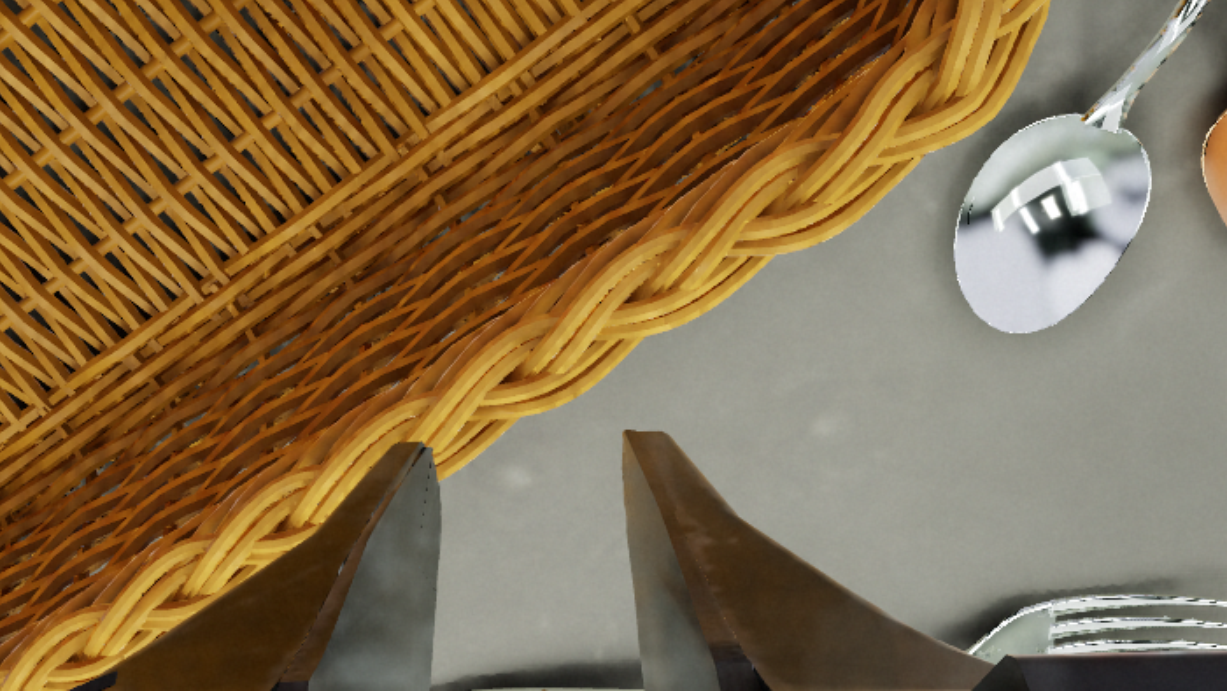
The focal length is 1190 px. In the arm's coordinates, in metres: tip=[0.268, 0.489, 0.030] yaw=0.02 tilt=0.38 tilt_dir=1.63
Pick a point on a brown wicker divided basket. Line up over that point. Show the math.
Brown wicker divided basket: pixel (978, 53)
Where the gripper would land: (536, 193)
Gap right in the picture: about 0.061 m
Gap up in the picture: about 0.033 m
Picture right, in the arm's axes = (cos(yaw), sin(yaw)) = (cos(0.02), sin(0.02)) = (1.000, 0.020)
Picture up, in the arm's axes = (-sin(yaw), cos(yaw)) = (-0.020, 1.000)
Move = gap right * picture right + gap up * picture up = 0.061 * (1.000, 0.020) + 0.033 * (-0.020, 1.000) = (0.060, 0.034) m
Goal = tip + move = (0.268, 0.489) + (0.060, 0.034) = (0.328, 0.523) m
Distance to move = sqrt(0.060^2 + 0.034^2) = 0.069 m
Lined up before the move (within 0.02 m)? 0.069 >= 0.02, so no
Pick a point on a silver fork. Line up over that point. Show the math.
Silver fork: pixel (1026, 625)
Where the gripper would land: (536, 193)
Gap right in the picture: about 0.109 m
Gap up in the picture: about -0.120 m
Picture right, in the arm's axes = (cos(yaw), sin(yaw)) = (cos(0.02), sin(0.02)) = (1.000, 0.020)
Picture up, in the arm's axes = (-sin(yaw), cos(yaw)) = (-0.020, 1.000)
Move = gap right * picture right + gap up * picture up = 0.109 * (1.000, 0.020) + (-0.120) * (-0.020, 1.000) = (0.111, -0.118) m
Goal = tip + move = (0.268, 0.489) + (0.111, -0.118) = (0.379, 0.371) m
Distance to move = sqrt(0.111^2 + (-0.118)^2) = 0.162 m
Lined up before the move (within 0.02 m)? 0.162 >= 0.02, so no
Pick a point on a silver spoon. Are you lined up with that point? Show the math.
Silver spoon: pixel (1031, 209)
Where the gripper would land: (536, 193)
Gap right in the picture: about 0.096 m
Gap up in the picture: about -0.015 m
Picture right, in the arm's axes = (cos(yaw), sin(yaw)) = (cos(0.02), sin(0.02)) = (1.000, 0.020)
Picture up, in the arm's axes = (-sin(yaw), cos(yaw)) = (-0.020, 1.000)
Move = gap right * picture right + gap up * picture up = 0.096 * (1.000, 0.020) + (-0.015) * (-0.020, 1.000) = (0.096, -0.013) m
Goal = tip + move = (0.268, 0.489) + (0.096, -0.013) = (0.364, 0.476) m
Distance to move = sqrt(0.096^2 + (-0.013)^2) = 0.097 m
Lined up (within 0.02 m)? 0.097 >= 0.02, so no
